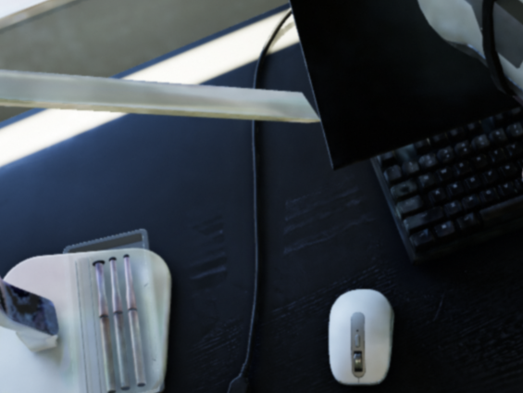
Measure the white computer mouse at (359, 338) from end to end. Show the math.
Actual size ~ 9.4 cm
Opposite edges: (357, 384), (363, 289)
Size in the image = sqrt((363 - 357)**2 + (384 - 289)**2) = 95 px
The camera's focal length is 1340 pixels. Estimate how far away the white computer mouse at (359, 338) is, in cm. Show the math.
Distance from the camera = focal length * actual size / size in the image = 1340 * 9.4 / 95 = 132.6 cm
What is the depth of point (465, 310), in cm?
131.3
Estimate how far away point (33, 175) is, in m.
1.449
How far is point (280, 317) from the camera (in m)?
1.329
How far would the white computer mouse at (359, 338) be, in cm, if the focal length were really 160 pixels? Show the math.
Distance from the camera = focal length * actual size / size in the image = 160 * 9.4 / 95 = 15.8 cm
